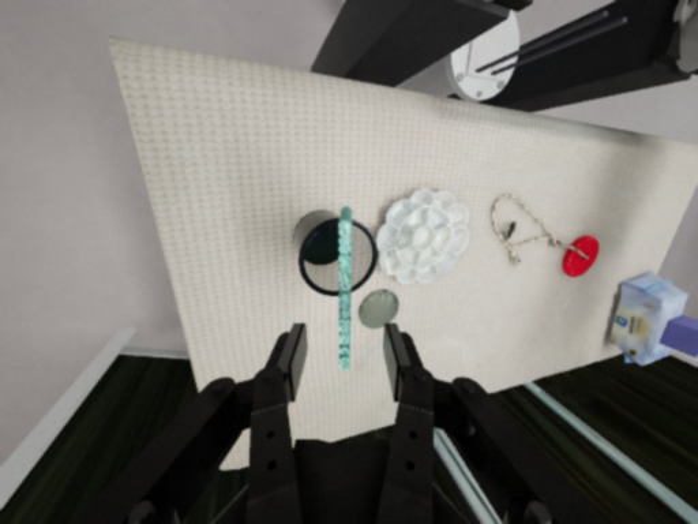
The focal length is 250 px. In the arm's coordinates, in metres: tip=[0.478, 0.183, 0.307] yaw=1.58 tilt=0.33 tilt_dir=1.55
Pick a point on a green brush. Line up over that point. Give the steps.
Green brush: pixel (342, 249)
Going straight down, the gripper lands at: (294, 241)
Gap right in the picture ≈ 0.009 m
Gap up in the picture ≈ 0.045 m (measured in the arm's xy plane; from this camera angle, the point appears below the landing spot)
Picture right, in the arm's axes = (cos(yaw), sin(yaw)) = (cos(1.58), sin(1.58)) = (-0.009, 1.000)
Picture up, in the arm's axes = (-sin(yaw), cos(yaw)) = (-1.000, -0.009)
Move = gap right · picture right + gap up · picture up = 0.009 · (-0.009, 1.000) + 0.045 · (-1.000, -0.009) = (-0.045, 0.009) m
Target = tip + move = (0.478, 0.183) + (-0.045, 0.009) = (0.433, 0.192) m
Length of the move = √((-0.045)² + 0.009²) = 0.046 m
Already lined up (within 0.02 m)? 0.046 ≥ 0.02, so no
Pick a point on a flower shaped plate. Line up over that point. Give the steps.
Flower shaped plate: pixel (413, 253)
Going straight down, the gripper lands at: (294, 241)
Gap right in the picture ≈ 0.195 m
Gap up in the picture ≈ -0.036 m
Picture right, in the arm's axes = (cos(yaw), sin(yaw)) = (cos(1.58), sin(1.58)) = (-0.009, 1.000)
Picture up, in the arm's axes = (-sin(yaw), cos(yaw)) = (-1.000, -0.009)
Move = gap right · picture right + gap up · picture up = 0.195 · (-0.009, 1.000) + (-0.036) · (-1.000, -0.009) = (0.034, 0.195) m
Target = tip + move = (0.478, 0.183) + (0.034, 0.195) = (0.512, 0.378) m
Length of the move = √(0.034² + 0.195²) = 0.198 m
Already lined up (within 0.02 m)? 0.198 ≥ 0.02, so no
